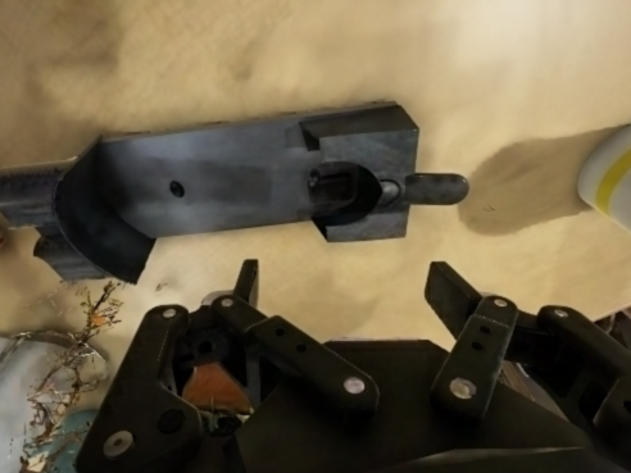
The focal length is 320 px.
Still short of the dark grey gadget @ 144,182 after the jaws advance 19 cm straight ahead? Nope
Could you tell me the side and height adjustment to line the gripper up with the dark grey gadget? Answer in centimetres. Move 14.9 cm left and 1.9 cm up to align with the dark grey gadget.
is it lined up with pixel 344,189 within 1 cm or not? Nope
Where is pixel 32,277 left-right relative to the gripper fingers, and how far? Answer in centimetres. Best guess: 30.5 cm left.
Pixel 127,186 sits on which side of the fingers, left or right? Left.
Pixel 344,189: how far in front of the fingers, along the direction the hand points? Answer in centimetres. Pixel 344,189 is 11.3 cm ahead.
